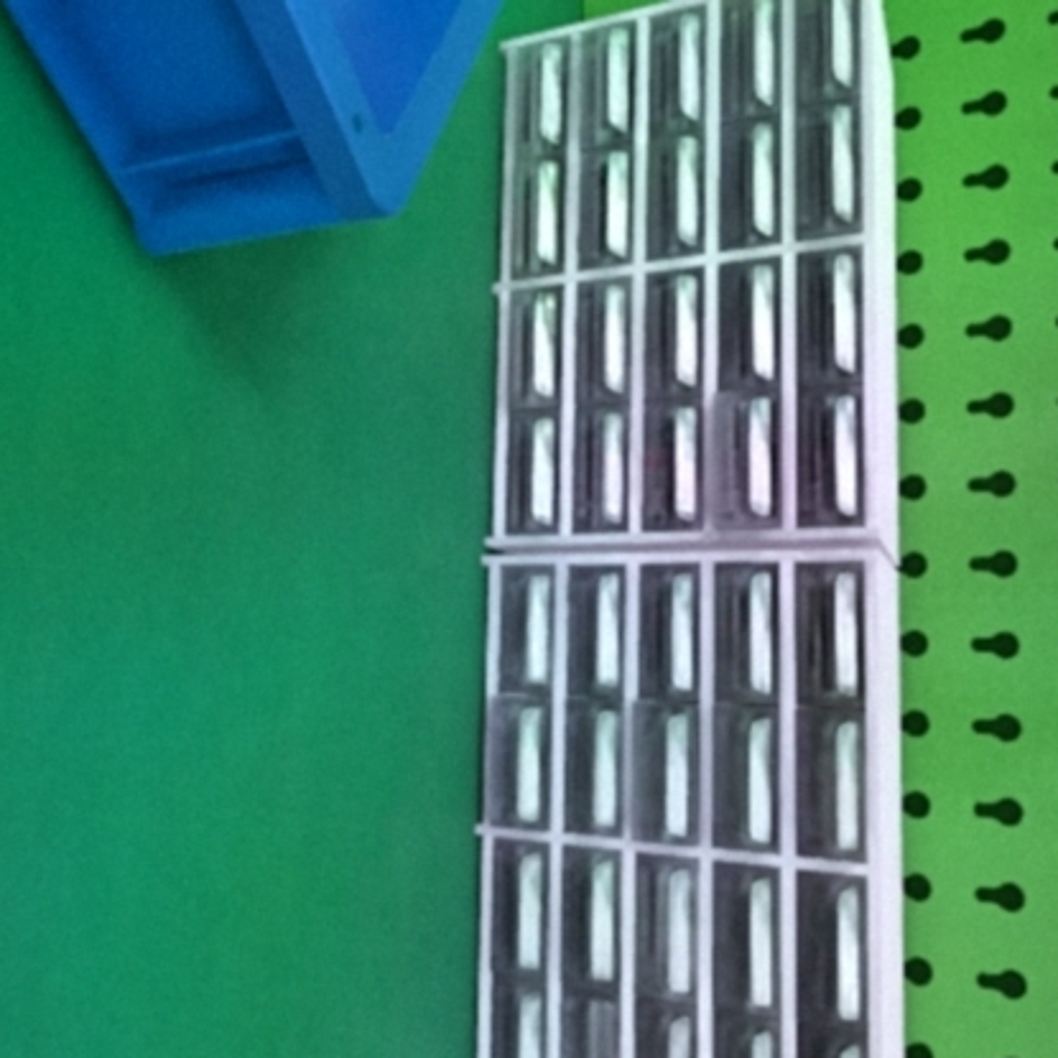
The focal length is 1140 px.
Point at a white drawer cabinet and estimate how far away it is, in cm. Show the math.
Pixel: (766, 755)
Edge pixels: (476, 824), (899, 824)
Size in pixels = 899 - 476 = 423 px
True size ~ 22.8 cm
Depth = focal length * true size / size in pixels = 1140 * 22.8 / 423 = 61.4 cm
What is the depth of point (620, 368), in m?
0.669
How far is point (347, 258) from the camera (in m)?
0.552
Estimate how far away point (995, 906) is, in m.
0.681
